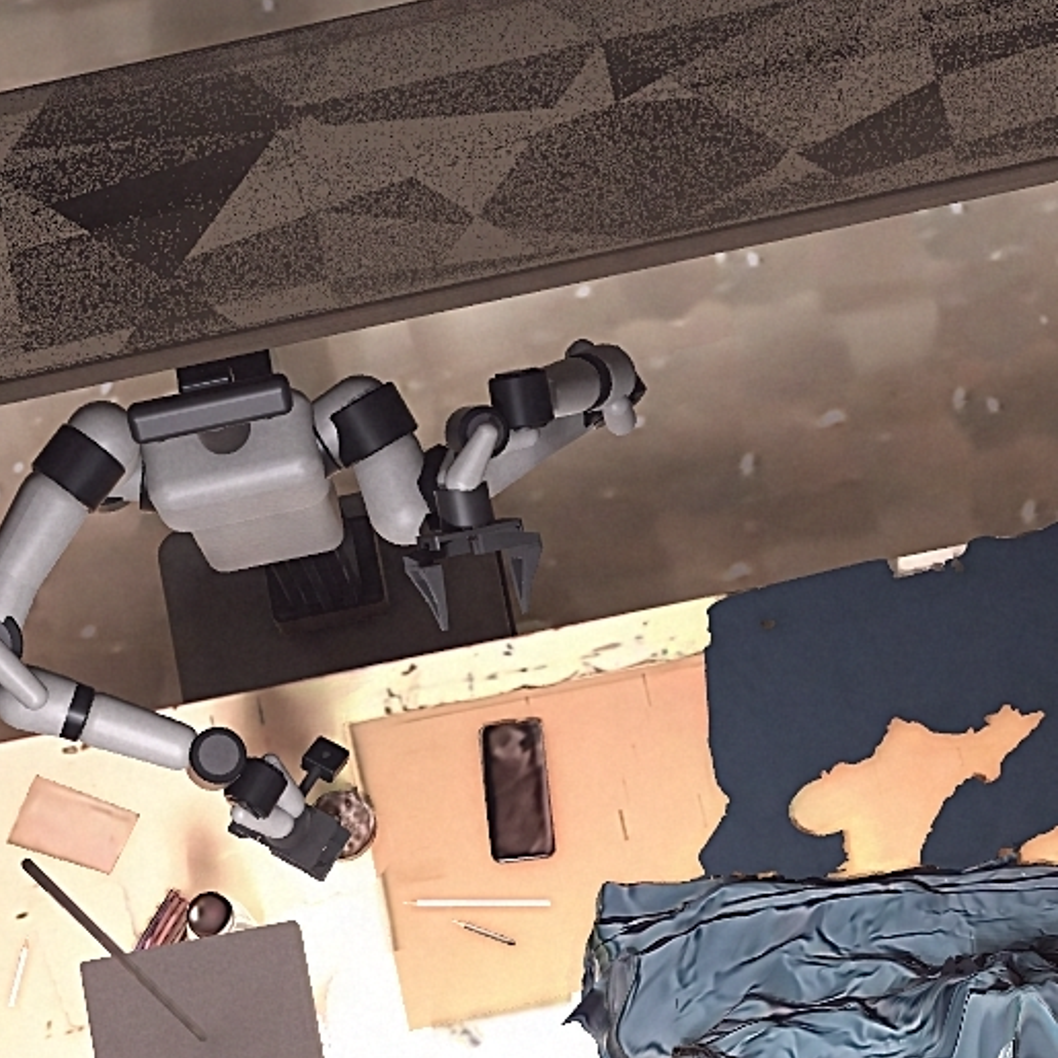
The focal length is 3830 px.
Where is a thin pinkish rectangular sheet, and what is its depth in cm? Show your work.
Position in the image: (44, 812)
Edges: (20, 808), (123, 847)
Apparent span = sqrt((123 - 20)^2 + (847 - 808)^2) = 110 px
True span ≈ 13.6 cm
Distance from the camera = focal length * true span / apparent span = 3830 * 13.6 / 110 = 473.5 cm
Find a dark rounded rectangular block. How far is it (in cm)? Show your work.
Position in the image: (506, 781)
Edges: (508, 723), (524, 860)
Apparent span = sqrt((524 - 508)^2 + (860 - 723)^2) = 138 px
True span ≈ 16.8 cm
Distance from the camera = focal length * true span / apparent span = 3830 * 16.8 / 138 = 466.3 cm
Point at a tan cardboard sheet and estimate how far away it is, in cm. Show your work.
Position in the image: (430, 830)
Edges: (376, 877), (724, 809)
Apparent span = sqrt((724 - 376)^2 + (877 - 809)^2) = 355 px
True span ≈ 42.2 cm
Distance from the camera = focal length * true span / apparent span = 3830 * 42.2 / 355 = 455.3 cm
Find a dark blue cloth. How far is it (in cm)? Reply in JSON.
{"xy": [1003, 646], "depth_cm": 451.9}
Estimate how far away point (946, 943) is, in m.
4.421
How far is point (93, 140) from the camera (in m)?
2.517
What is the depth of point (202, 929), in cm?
432.9
